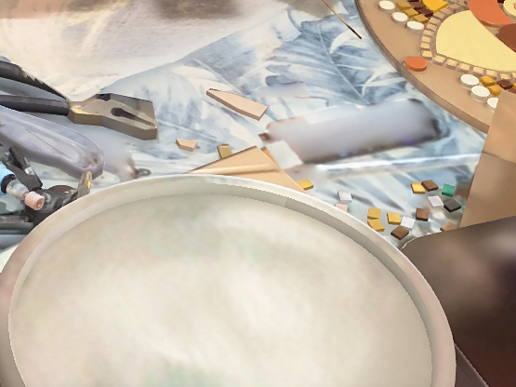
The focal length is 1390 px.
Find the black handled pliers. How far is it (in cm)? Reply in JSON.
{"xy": [121, 114], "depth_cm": 103.8}
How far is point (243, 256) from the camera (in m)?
0.733
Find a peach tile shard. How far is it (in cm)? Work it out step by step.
Location: (244, 109)
Edge pixels: (206, 91), (263, 114)
Size in the image = √((263 − 206)² + (114 − 91)²) = 61 px
True size ≈ 5.1 cm
Distance from the camera = focal length × true size / size in the image = 1390 × 5.1 / 61 = 116.2 cm
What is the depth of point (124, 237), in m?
0.731
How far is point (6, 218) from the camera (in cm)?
92.9
